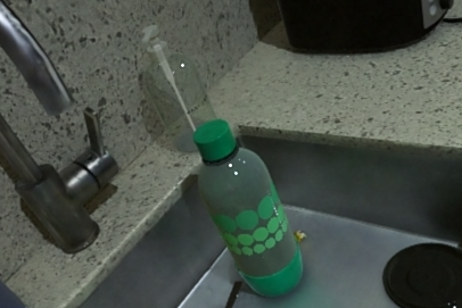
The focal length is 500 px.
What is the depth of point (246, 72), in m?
0.85
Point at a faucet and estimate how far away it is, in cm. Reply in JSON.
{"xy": [56, 197], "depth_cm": 58.6}
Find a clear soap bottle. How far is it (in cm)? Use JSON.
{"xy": [181, 80], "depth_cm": 64.4}
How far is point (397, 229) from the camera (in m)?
0.67
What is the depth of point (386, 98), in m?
0.65
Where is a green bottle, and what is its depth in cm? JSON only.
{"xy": [247, 208], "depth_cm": 55.6}
